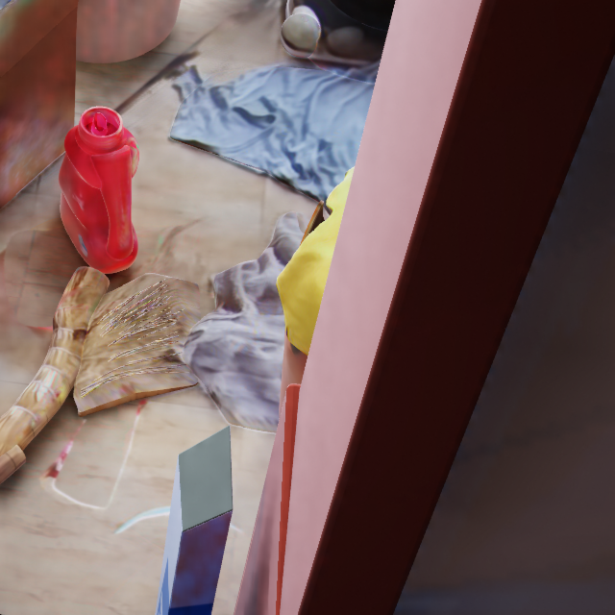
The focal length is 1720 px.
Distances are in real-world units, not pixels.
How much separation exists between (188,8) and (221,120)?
0.23 m

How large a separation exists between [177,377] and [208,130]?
418 millimetres

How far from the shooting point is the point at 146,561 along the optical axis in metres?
1.96

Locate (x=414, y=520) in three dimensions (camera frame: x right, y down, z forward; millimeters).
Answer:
(69, 137, 1109)

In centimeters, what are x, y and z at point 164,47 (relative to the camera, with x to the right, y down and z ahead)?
(-20.3, -37.0, 245.2)

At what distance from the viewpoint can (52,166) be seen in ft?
7.51

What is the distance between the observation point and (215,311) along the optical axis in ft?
7.06

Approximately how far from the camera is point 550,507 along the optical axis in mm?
1116

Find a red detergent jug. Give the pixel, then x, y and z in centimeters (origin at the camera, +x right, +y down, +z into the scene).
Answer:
[112,244], at (-24.1, -7.8, 213.3)

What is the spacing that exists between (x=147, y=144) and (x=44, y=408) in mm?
481

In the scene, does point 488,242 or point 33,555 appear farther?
point 33,555

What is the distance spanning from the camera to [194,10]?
8.225ft

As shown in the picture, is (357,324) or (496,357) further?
(357,324)

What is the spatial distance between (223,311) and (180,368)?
0.10 m

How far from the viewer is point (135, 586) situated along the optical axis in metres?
1.94

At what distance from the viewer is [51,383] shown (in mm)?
2026

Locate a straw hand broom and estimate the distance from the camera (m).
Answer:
[156,309], 2.119 m

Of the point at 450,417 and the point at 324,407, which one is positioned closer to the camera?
the point at 450,417

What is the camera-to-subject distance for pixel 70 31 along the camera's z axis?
2.13 meters
